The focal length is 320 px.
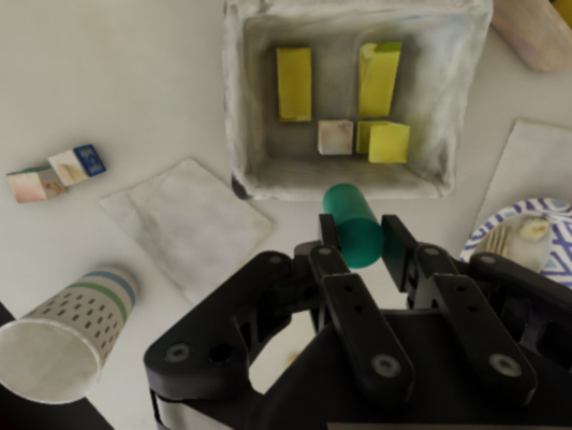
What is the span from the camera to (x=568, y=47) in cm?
24.6

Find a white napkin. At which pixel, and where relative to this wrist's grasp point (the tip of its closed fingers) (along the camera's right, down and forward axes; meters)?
(204, 238), offset (-0.125, 0.016, 0.193)

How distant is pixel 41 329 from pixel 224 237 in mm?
191

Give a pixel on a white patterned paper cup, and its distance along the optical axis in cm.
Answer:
(34, 355), 31.0 cm

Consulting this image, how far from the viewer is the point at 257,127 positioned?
0.947 feet

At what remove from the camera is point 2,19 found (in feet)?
0.956

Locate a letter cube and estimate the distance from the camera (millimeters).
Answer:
(70,161), 304 millimeters

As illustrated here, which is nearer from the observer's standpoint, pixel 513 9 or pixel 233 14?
pixel 233 14

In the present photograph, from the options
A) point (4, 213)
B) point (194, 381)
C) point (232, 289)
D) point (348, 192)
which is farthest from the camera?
point (4, 213)

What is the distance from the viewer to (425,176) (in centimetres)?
26.4

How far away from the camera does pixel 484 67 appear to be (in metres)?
0.303

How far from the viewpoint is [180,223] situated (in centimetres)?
35.3

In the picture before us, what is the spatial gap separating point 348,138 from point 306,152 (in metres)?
0.049

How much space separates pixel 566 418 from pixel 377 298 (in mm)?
340

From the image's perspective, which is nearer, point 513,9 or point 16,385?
point 513,9

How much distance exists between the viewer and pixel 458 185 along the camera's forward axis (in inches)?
13.50

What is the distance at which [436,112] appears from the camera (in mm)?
253

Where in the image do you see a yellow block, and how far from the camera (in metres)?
(301,61), 0.281 metres

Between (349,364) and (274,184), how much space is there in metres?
0.195

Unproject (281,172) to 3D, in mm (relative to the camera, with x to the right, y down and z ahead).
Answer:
(-3, -37, 284)

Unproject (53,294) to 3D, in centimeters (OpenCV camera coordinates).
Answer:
(-26.6, 9.0, 38.5)
